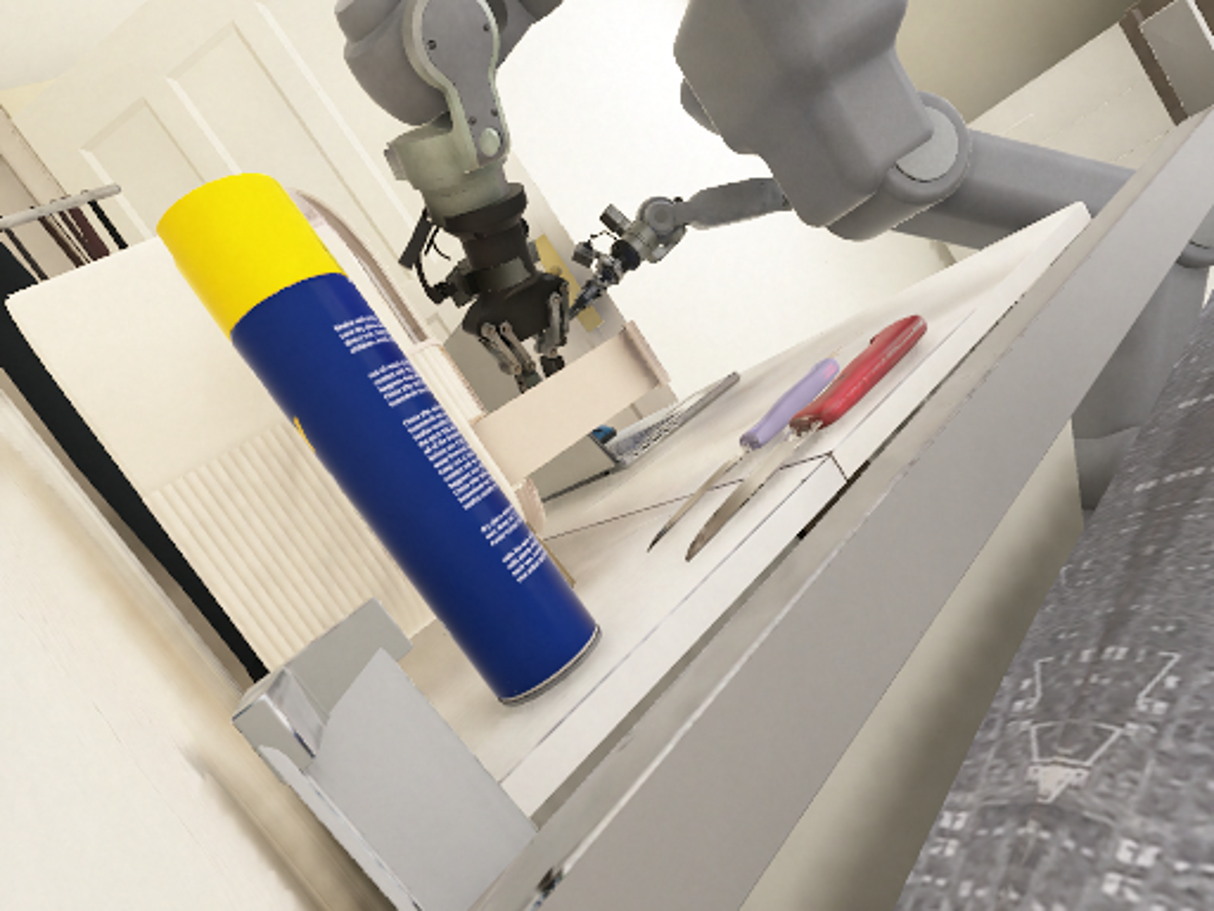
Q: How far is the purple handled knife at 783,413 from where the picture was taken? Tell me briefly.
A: Approximately 48.2 cm.
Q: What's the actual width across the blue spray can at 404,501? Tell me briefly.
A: Probably around 5.5 cm.
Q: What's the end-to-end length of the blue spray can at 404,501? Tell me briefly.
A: Maybe 19.9 cm.
